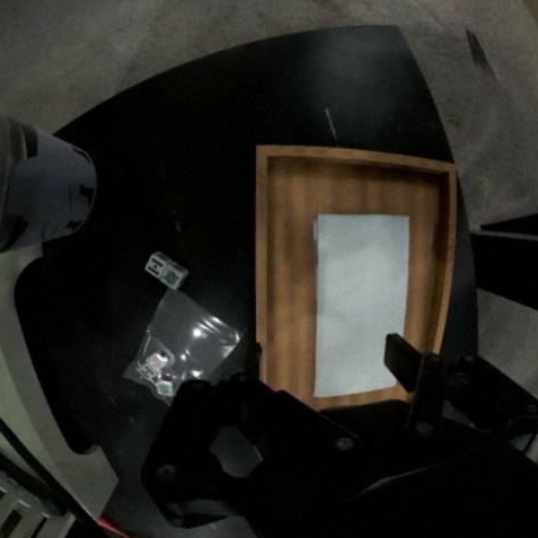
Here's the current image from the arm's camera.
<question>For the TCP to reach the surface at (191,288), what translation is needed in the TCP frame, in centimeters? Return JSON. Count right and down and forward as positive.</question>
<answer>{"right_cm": -10.1, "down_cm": -2.1, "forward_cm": 7.3}</answer>
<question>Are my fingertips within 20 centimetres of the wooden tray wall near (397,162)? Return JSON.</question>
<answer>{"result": true}</answer>
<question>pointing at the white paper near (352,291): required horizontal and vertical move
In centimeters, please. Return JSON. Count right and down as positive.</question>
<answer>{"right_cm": 3.6, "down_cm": -2.1}</answer>
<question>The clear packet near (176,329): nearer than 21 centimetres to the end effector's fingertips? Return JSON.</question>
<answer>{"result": true}</answer>
